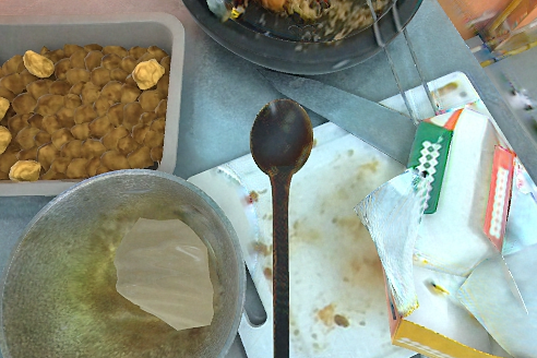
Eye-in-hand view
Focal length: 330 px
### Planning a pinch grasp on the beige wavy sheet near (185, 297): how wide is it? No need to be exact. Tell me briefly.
It measures about 7 cm.

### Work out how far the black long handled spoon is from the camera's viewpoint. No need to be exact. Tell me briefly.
About 21 cm.

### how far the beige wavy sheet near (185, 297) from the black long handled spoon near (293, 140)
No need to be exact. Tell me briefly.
Roughly 17 cm in a straight line.

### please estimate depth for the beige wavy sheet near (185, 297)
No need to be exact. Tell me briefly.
The camera is 28 cm from the beige wavy sheet near (185, 297).

